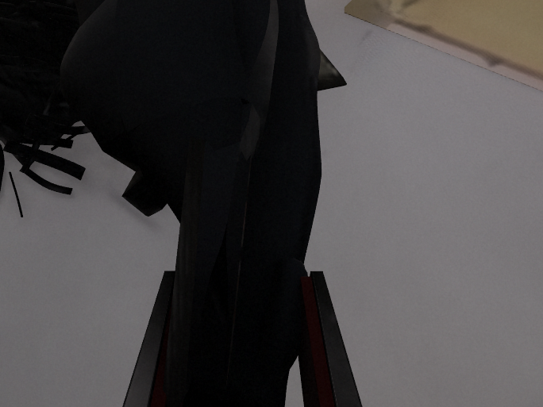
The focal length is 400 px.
the surface at (x=39, y=140) camera depth	34.3 cm
the surface at (x=159, y=320) camera depth	9.9 cm
the surface at (x=62, y=15) camera depth	38.1 cm
the surface at (x=234, y=54) camera depth	12.5 cm
the surface at (x=229, y=299) camera depth	9.7 cm
the surface at (x=481, y=1) camera depth	49.0 cm
the surface at (x=481, y=1) to the surface at (x=62, y=15) dist	48.4 cm
the surface at (x=533, y=26) camera distance	47.1 cm
